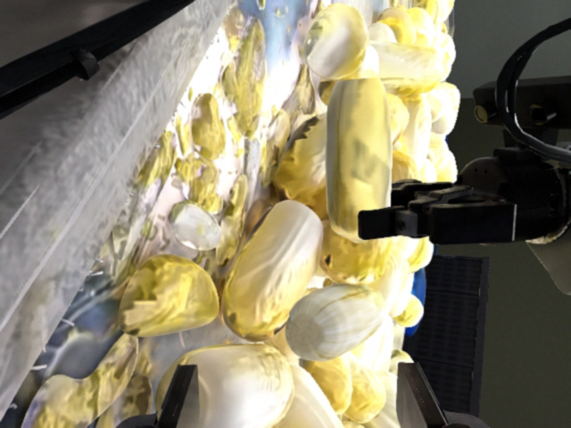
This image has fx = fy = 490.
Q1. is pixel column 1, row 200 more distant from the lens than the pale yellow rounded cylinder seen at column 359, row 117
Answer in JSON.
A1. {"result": false}

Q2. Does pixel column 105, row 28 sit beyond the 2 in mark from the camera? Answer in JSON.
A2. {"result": true}

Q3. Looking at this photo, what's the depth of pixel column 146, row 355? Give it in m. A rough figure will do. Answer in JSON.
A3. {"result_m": 0.34}

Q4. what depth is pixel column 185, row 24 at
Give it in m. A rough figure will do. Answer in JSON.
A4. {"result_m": 0.31}

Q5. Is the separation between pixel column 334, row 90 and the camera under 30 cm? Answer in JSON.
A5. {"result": false}

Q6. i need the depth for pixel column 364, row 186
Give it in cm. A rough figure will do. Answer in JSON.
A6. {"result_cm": 35}

